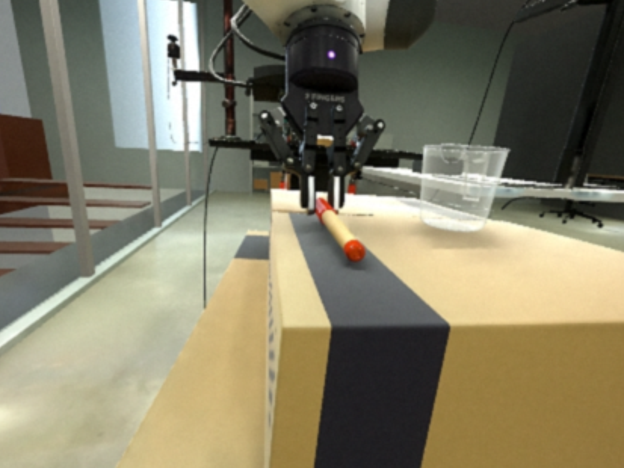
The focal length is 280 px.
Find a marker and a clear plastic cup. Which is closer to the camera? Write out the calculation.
Marker: pixel (339, 234), depth ≈ 20.4 cm
Clear plastic cup: pixel (461, 184), depth ≈ 27.7 cm
Depths: 20.4 < 27.7
Closer to the camera: marker
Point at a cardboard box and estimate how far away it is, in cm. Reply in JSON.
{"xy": [367, 424], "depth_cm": 12.4}
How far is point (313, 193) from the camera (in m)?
0.28
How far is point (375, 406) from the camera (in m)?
0.12
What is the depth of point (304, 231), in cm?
25.8
